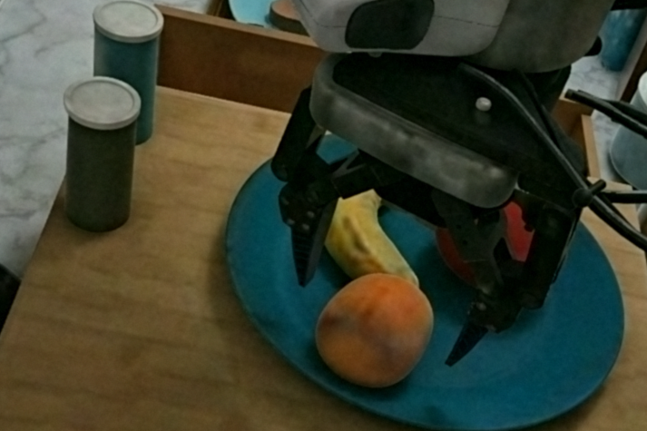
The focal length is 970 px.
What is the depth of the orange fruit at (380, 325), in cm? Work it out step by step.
Real size ≈ 6.9 cm
Endpoints: (334, 371), (418, 288)
Apparent size = sqrt((418 - 334)^2 + (371 - 288)^2) = 118 px
Depth = focal length * real size / apparent size = 970 * 6.9 / 118 = 56.7 cm
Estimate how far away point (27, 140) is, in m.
0.841
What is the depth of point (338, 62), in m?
0.366
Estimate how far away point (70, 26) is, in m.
0.958
